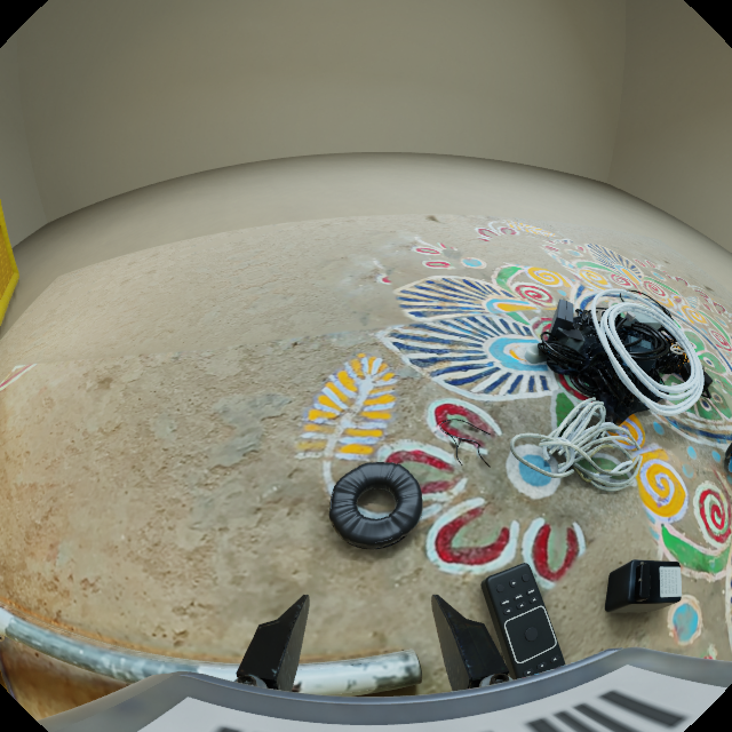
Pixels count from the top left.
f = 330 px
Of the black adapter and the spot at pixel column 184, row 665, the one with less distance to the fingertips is the spot at pixel column 184, row 665.
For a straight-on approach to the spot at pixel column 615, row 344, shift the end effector 12.9 in to the right and 5.8 in up.
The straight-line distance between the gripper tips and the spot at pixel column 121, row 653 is 8.8 in.
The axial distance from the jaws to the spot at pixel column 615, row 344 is 8.8 in.
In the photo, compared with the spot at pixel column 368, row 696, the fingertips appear higher.
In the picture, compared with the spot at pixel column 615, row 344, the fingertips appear lower.
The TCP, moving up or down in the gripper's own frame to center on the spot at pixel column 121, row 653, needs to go 4.6 in down.
